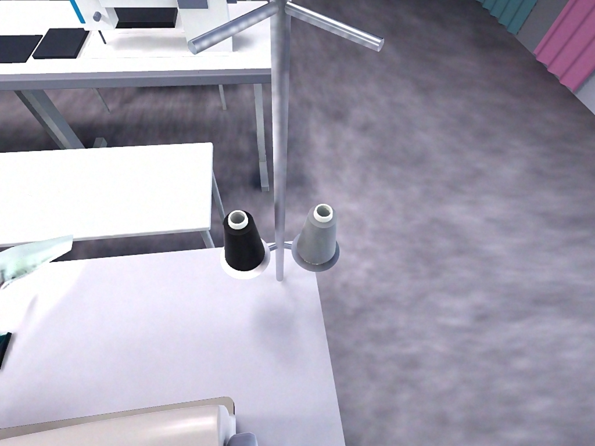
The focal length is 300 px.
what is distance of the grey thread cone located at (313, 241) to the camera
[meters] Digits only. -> 0.45
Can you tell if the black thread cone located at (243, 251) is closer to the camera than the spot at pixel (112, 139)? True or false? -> True.
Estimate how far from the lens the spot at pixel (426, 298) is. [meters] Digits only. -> 1.44
